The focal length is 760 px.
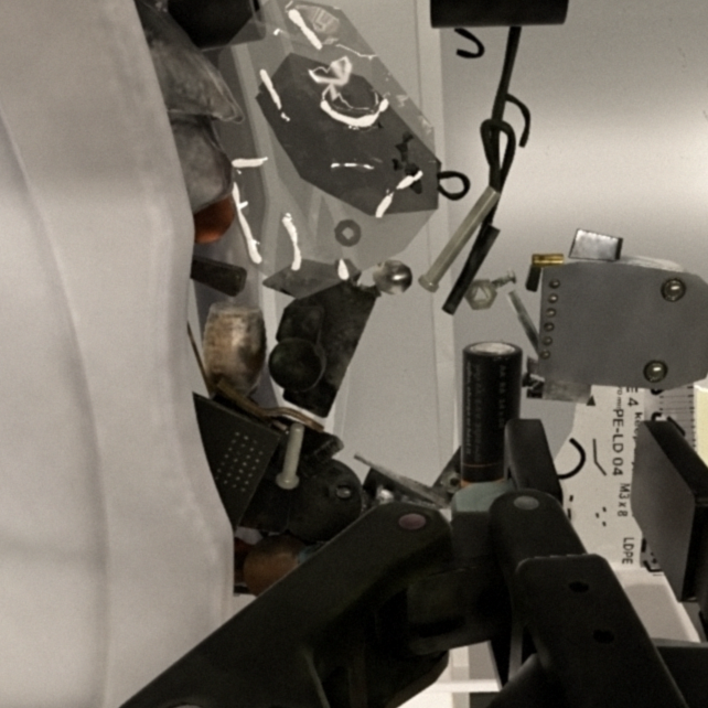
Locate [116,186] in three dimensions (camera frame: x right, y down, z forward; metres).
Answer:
(-0.035, -0.025, 0.122)

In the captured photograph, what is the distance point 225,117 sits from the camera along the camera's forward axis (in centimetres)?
15.3

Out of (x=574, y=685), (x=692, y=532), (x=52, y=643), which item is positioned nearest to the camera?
(x=574, y=685)

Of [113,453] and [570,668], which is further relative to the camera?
[113,453]

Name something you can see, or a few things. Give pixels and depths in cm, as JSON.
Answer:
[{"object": "gray flat component", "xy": [601, 308], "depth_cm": 16.0}, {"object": "black looped cord", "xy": [493, 125], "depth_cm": 16.4}]

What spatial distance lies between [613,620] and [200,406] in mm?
116

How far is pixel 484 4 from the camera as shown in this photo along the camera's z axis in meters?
0.153

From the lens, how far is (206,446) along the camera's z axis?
0.587 feet

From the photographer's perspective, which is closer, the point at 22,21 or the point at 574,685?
the point at 574,685

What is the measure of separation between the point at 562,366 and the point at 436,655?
0.074 metres

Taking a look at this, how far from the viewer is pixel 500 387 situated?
171mm

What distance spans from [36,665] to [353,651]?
3.35 inches

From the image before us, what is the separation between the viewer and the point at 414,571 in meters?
0.106

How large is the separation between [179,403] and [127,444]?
11mm

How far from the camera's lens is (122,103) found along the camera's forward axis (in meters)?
0.118

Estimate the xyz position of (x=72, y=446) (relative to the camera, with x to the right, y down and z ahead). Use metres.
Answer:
(-0.048, 0.016, 0.137)

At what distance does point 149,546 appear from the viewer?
0.138m

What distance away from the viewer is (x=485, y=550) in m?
0.114
